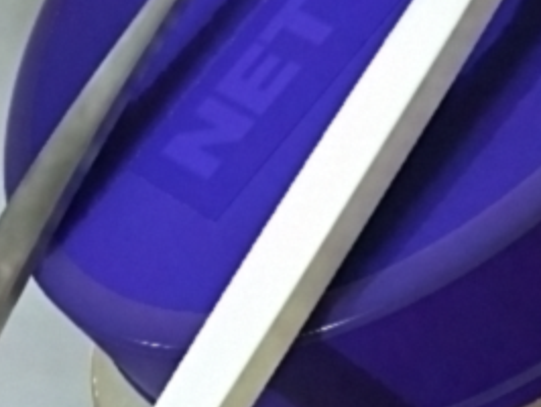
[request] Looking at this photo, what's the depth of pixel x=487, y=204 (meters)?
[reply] Roughly 0.419 m
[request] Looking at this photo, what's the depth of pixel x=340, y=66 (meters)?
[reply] Roughly 0.449 m
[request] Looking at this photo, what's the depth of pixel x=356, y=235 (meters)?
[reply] Roughly 0.425 m
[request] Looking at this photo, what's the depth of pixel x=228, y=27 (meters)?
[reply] Roughly 0.467 m
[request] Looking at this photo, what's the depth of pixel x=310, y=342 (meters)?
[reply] Roughly 0.425 m
